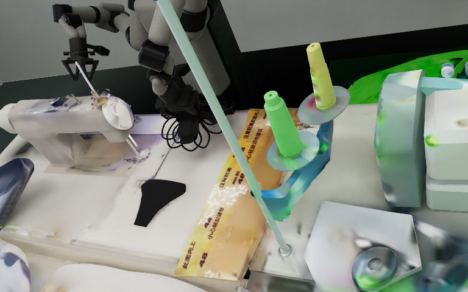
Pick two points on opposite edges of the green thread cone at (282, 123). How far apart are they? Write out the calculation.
Actual size ≈ 4.0 cm
Edge pixels: (271, 128), (292, 119)
Size in the image = √((292 - 271)² + (128 - 119)²) = 23 px
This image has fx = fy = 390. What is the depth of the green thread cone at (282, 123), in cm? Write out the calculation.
Distance from the camera = focal length × actual size / size in the image = 390 × 4.0 / 23 = 67.8 cm
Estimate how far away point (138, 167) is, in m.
1.232
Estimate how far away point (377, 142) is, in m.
0.716
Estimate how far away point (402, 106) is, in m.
0.702
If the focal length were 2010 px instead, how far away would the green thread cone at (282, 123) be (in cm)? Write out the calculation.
Distance from the camera = focal length × actual size / size in the image = 2010 × 4.0 / 23 = 349.6 cm
